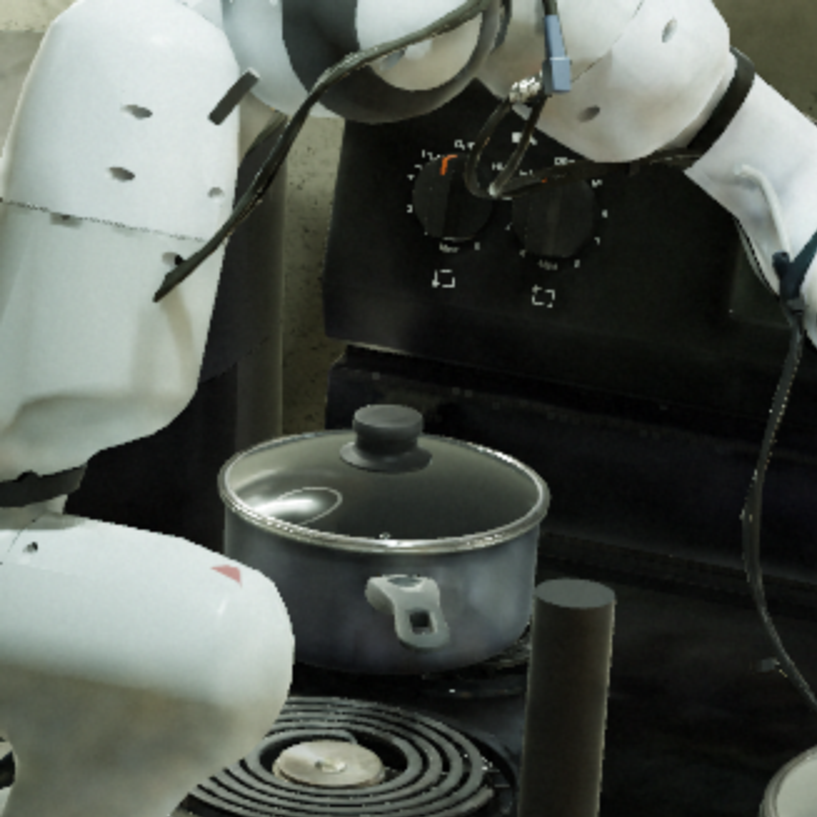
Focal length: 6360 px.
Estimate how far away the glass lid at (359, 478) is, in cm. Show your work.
Real size ≈ 19.3 cm
Opposite edges: (217, 478), (542, 478)
Size in the image = 542 − 217 = 325 px
Distance = focal length × real size / size in the image = 6360 × 19.3 / 325 = 377.7 cm
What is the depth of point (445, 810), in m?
3.546
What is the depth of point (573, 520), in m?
3.949
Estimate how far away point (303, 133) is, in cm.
406.9
